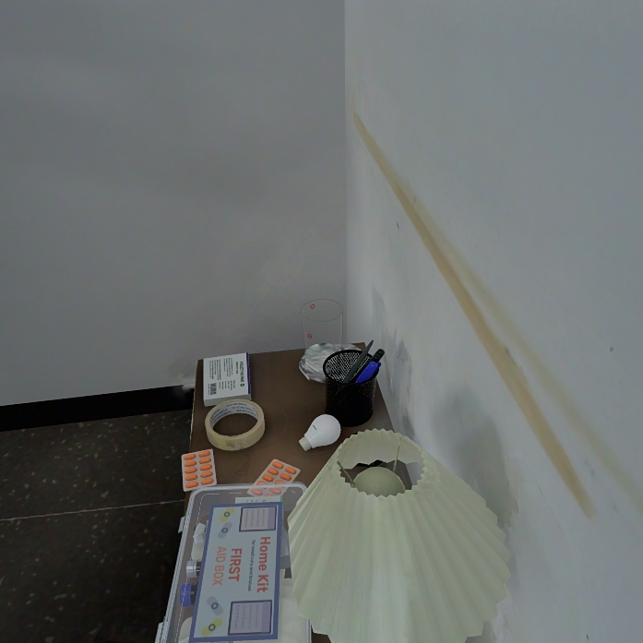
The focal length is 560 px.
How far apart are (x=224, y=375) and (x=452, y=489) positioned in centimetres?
55.6

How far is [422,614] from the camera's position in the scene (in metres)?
0.464

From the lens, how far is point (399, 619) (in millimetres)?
464

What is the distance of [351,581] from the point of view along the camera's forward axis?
1.557ft

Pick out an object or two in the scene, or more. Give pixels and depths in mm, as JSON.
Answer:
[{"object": "clear container", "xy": [319, 319], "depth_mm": 1000}, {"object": "black mesh pen holder", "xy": [358, 413], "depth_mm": 875}, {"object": "tape roll", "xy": [233, 443], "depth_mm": 843}, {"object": "orange pill strip", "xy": [205, 466], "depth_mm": 821}, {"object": "cream table lamp", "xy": [443, 555], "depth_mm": 472}]

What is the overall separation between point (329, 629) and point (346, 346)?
60.1 centimetres

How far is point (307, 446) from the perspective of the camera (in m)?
0.838

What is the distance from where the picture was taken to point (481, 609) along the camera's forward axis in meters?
0.484

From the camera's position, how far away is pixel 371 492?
50.2 cm

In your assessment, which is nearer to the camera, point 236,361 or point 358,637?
point 358,637

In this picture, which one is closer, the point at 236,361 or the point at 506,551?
the point at 506,551

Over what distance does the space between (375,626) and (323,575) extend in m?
0.060

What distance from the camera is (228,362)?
3.325ft

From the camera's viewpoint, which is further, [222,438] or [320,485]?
[222,438]

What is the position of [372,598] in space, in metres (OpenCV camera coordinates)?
(0.043, 0.235, 0.470)

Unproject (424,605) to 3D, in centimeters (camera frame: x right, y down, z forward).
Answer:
(8.7, 23.8, 46.4)

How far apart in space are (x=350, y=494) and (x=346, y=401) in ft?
1.341

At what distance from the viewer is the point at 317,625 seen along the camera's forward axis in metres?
0.490
